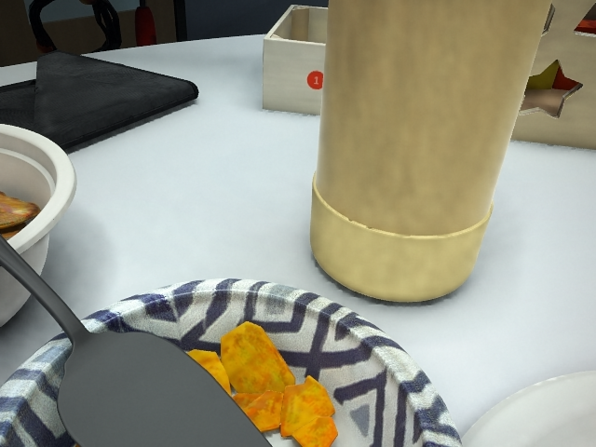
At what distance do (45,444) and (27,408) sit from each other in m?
0.01

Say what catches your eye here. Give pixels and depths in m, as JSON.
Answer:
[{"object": "black cloth", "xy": [100, 103], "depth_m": 0.416}, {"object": "orange chip", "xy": [317, 403], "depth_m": 0.206}, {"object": "tan water bottle", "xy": [443, 108], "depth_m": 0.207}]

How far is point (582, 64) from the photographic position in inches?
15.66

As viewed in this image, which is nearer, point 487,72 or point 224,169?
point 487,72

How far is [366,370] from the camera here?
19.8 centimetres

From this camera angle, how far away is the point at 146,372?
0.608ft

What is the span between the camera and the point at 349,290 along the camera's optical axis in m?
0.28

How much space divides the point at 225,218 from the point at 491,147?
16.4 centimetres

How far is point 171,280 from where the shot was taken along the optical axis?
0.28 meters

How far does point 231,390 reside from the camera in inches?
8.62

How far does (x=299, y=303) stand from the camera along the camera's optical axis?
0.691 ft

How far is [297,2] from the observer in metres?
2.14

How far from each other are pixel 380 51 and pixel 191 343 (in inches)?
5.43

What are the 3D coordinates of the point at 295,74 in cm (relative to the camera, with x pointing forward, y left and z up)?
(44.6, 0.2, 12.4)

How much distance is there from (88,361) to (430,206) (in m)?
0.15

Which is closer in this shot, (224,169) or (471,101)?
(471,101)

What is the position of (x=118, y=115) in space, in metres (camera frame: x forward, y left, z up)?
(0.409, 0.138, 0.083)

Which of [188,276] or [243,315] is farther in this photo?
[188,276]
